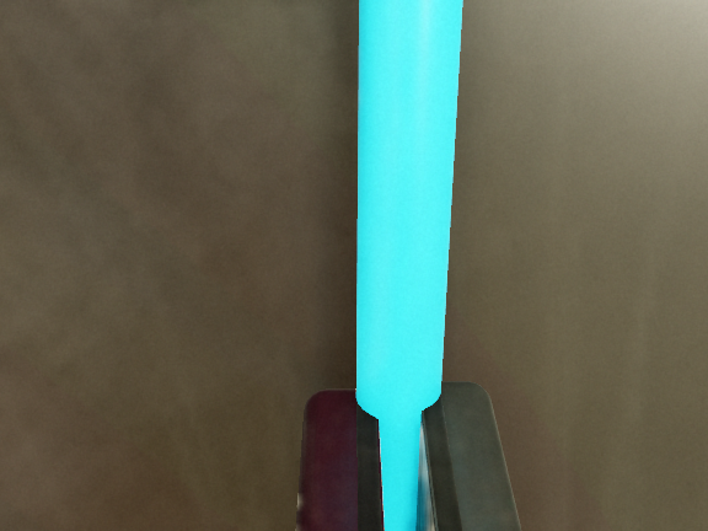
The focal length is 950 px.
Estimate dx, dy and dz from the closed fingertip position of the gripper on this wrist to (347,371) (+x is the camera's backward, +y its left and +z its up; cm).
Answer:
(-5.0, 0.5, 0.3)

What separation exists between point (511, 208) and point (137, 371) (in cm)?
5.9

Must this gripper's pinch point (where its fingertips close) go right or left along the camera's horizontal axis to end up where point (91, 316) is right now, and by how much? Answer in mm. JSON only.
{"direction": "left", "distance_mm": 41}

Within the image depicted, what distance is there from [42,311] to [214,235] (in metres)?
0.028

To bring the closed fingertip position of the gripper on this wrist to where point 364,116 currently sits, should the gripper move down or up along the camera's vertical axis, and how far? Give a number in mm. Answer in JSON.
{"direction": "up", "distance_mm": 30}

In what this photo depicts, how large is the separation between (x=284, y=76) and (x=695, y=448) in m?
0.084

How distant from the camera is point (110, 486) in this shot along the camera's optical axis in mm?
149

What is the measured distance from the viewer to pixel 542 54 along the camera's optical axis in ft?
0.388

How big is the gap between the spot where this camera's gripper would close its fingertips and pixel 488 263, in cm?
4.9

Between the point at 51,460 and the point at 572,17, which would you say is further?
the point at 51,460

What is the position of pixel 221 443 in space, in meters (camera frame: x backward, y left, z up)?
(-0.145, 0.020, -0.027)

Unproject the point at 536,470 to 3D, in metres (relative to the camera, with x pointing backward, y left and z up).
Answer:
(-0.148, -0.028, -0.032)

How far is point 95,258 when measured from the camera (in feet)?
0.429

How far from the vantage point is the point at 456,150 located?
0.124 m

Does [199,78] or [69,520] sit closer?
[199,78]

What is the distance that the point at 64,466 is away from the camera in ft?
0.482

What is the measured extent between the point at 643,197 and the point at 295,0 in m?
0.052

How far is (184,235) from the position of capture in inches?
5.09

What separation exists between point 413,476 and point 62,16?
72mm

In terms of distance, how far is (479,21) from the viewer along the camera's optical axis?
11.6cm

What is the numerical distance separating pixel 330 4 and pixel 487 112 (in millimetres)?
24

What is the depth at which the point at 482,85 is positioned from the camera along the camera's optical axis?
0.394ft

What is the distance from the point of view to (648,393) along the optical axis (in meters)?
0.141

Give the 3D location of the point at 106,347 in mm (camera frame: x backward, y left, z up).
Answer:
(-137, 36, -12)
